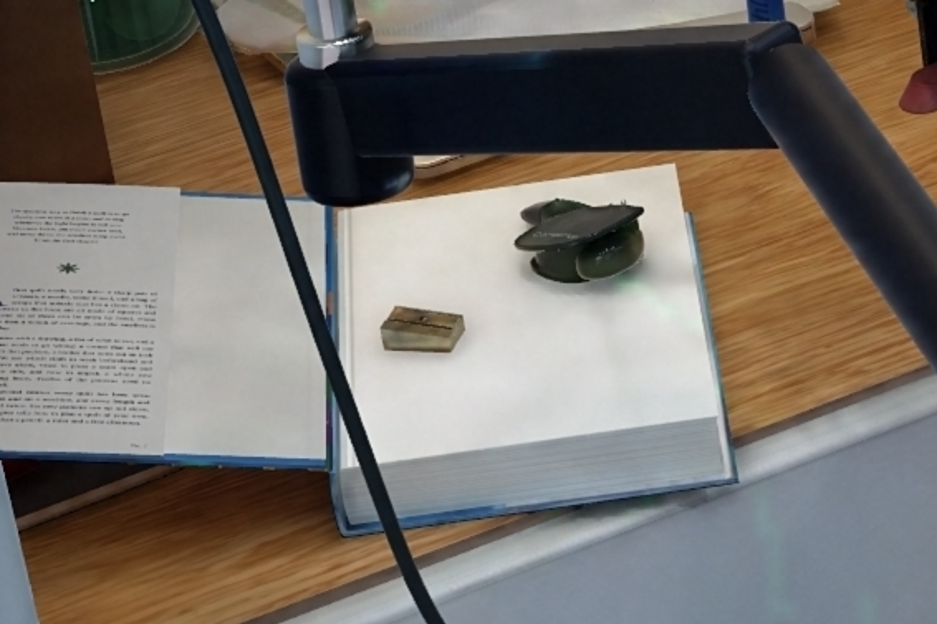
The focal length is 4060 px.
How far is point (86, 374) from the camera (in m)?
1.641
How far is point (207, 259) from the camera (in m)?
1.740
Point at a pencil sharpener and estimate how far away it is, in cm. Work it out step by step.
Position in the image: (411, 321)
Edges: (381, 327), (463, 331)
Size in pixels = sqrt((463 - 381)**2 + (331 - 327)**2) = 82 px
True size ~ 3.4 cm
Distance from the camera = focal length * true size / size in pixels = 4060 * 3.4 / 82 = 168.3 cm
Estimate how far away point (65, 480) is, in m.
1.668
